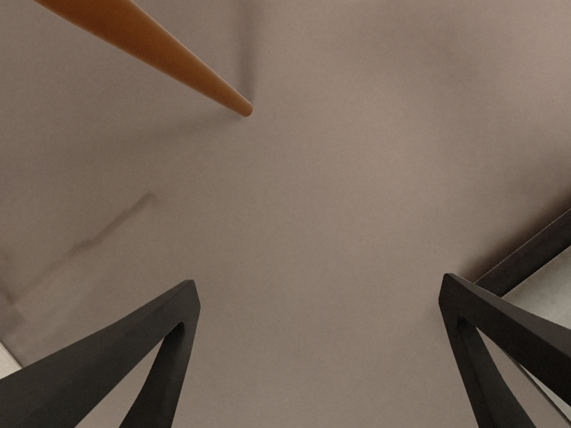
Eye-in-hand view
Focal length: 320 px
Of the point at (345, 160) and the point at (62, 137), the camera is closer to the point at (345, 160).
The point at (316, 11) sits 600 mm from the camera.
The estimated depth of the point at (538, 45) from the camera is 528 mm.
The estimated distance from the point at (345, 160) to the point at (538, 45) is 396 mm.
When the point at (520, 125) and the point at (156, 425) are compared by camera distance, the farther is the point at (520, 125).
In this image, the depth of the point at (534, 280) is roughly 433 mm.
